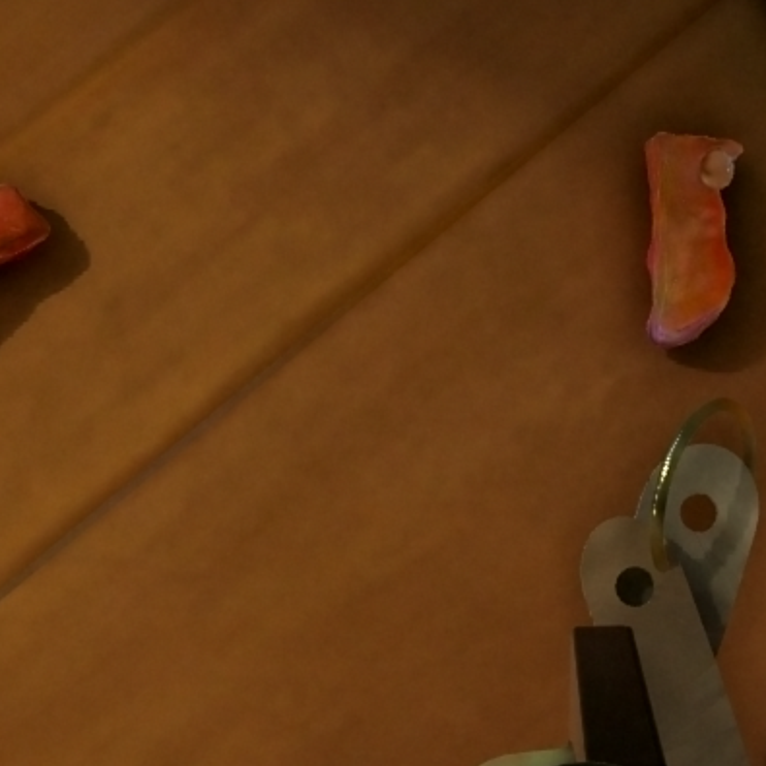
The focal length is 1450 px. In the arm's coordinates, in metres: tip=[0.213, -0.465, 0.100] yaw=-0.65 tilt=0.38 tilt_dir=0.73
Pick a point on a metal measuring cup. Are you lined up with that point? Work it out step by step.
Metal measuring cup: pixel (718, 588)
Going straight down, the gripper lands at: (702, 680)
Offset right in the image ~ 0.004 m
Offset up in the image ~ 0.012 m
Image right, in the arm's axes = (cos(yaw), sin(yaw)) = (cos(-0.65), sin(-0.65)) = (0.796, -0.605)
Image up, in the arm's axes = (-sin(yaw), cos(yaw)) = (0.605, 0.796)
Move = offset right * image right + offset up * image up = 0.004 * (0.796, -0.605) + 0.012 * (0.605, 0.796) = (0.010, 0.007) m
Goal = tip + move = (0.213, -0.465) + (0.010, 0.007) = (0.223, -0.458) m
Distance to move = sqrt(0.010**2 + 0.007**2) = 0.012 m
Lined up (within 0.02 m)? 0.012 < 0.02, so yes
